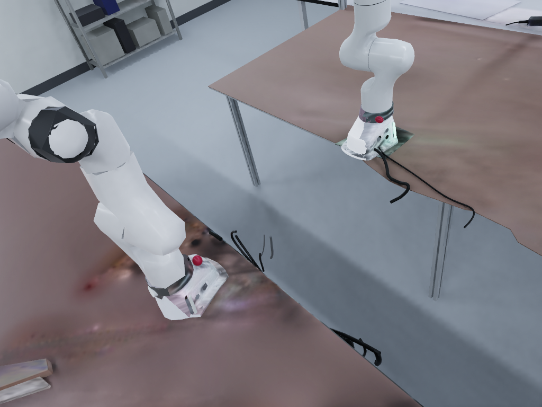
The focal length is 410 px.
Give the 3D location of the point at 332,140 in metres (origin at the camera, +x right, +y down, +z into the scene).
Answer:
(0.245, -0.252, 1.661)

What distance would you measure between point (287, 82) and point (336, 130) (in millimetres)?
515

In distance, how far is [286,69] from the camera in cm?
218.4

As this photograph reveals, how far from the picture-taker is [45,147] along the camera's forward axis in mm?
689

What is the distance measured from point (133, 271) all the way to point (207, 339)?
1.292 ft

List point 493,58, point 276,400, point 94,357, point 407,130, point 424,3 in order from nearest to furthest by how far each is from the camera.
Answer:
1. point 276,400
2. point 94,357
3. point 407,130
4. point 493,58
5. point 424,3

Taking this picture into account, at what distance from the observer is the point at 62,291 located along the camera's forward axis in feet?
4.479

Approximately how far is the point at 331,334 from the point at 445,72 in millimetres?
1366

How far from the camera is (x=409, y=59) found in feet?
4.305

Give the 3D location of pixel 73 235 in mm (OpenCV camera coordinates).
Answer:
(-746, 119, 1561)

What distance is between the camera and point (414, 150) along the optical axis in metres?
1.521

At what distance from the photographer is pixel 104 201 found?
0.905 meters

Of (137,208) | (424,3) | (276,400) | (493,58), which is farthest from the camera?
(424,3)

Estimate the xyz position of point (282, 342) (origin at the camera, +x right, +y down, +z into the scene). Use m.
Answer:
(0.030, 0.362, 1.083)

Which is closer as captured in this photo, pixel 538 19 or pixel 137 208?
pixel 137 208

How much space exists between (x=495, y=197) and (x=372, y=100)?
511 millimetres

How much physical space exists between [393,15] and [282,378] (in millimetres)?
2151

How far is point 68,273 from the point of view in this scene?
1.421 meters

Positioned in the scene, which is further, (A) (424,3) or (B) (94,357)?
(A) (424,3)

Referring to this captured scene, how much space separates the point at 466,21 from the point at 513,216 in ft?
4.560

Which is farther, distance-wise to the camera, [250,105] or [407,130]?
[250,105]

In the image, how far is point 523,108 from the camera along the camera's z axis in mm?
1568

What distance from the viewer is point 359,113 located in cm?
154.4
